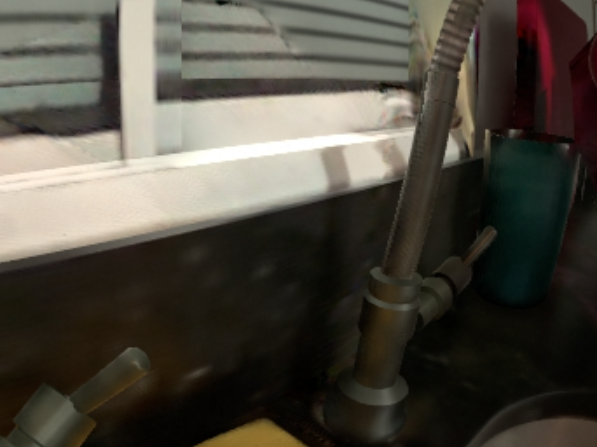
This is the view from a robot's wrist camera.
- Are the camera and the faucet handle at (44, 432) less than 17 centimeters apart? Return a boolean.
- True
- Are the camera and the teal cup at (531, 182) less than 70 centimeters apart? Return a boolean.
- True
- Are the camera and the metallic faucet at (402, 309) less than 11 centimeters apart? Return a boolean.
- False
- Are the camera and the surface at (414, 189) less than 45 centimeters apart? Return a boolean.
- True
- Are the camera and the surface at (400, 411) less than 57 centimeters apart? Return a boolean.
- True
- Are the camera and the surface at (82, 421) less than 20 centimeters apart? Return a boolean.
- True
